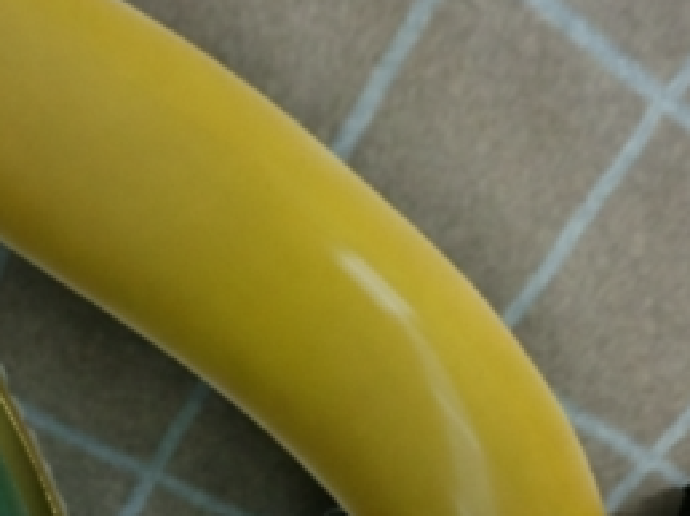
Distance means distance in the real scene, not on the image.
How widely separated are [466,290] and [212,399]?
0.049m

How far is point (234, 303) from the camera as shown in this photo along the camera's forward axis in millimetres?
67

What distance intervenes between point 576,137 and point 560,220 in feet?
0.040

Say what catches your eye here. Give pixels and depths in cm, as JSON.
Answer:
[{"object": "yellow banana", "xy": [250, 196], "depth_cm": 6.7}]

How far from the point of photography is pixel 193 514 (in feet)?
0.347

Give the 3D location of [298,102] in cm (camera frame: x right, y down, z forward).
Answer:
(-0.8, -2.1, 9.9)

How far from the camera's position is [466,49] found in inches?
3.92

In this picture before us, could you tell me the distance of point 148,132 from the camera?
0.217ft

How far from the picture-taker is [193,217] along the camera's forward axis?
2.60 inches

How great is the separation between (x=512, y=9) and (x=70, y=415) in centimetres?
9.3

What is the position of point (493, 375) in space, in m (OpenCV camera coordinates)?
(0.017, 0.015, 0.074)

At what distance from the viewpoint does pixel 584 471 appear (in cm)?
8.4

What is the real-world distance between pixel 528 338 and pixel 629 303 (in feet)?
0.057

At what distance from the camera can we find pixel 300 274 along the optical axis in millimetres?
67

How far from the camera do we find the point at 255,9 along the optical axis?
96 millimetres
